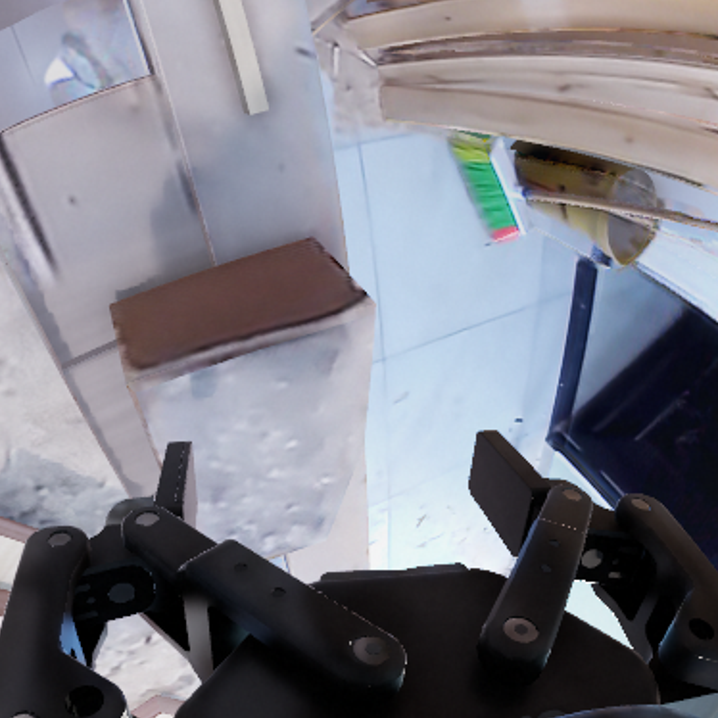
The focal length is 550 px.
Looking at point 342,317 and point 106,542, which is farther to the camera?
point 342,317

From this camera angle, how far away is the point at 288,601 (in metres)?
0.078

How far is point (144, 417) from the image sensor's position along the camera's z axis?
7.01 inches

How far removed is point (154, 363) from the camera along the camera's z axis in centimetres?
17.9

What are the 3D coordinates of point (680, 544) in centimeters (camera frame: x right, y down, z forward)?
(7.6, 3.6, 10.7)

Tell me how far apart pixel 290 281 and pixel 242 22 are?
0.106 m

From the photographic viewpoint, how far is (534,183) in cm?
133.8

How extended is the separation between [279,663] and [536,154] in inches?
58.17

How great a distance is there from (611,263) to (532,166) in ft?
1.009

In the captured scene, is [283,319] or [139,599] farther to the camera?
[283,319]

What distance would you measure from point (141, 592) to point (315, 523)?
0.556ft

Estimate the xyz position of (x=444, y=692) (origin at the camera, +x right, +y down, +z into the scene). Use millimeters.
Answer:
(15, 48, 70)

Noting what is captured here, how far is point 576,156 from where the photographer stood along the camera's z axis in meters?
1.260

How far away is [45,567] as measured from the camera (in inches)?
3.30

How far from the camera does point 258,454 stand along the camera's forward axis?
21.9cm

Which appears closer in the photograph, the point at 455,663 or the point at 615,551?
the point at 455,663

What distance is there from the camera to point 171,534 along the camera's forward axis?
0.323ft
